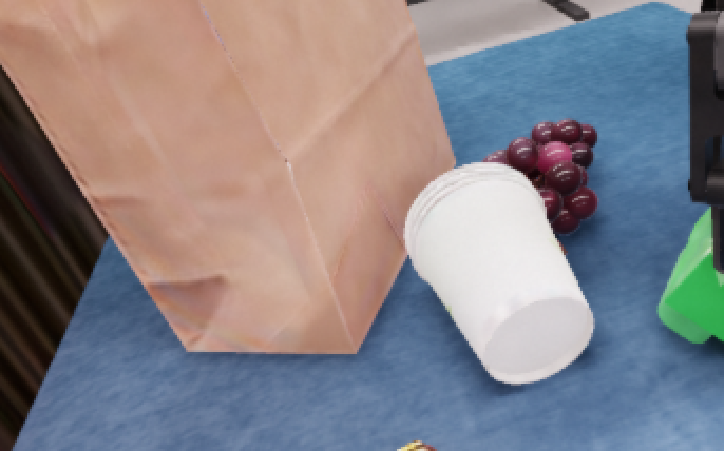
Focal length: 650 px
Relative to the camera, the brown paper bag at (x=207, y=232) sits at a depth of 34.0 centimeters.
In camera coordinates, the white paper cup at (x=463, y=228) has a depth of 30.0 centimeters.
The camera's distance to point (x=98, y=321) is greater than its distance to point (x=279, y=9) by 14.3 centimeters.
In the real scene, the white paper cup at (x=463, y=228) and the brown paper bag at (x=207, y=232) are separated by 12.7 centimeters, point to point.
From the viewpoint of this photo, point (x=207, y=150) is 31.1 centimeters away.
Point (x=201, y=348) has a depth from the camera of 39.2 centimeters.
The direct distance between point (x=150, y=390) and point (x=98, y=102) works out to 15.7 centimeters.
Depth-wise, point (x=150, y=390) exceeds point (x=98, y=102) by 5.9 centimeters.
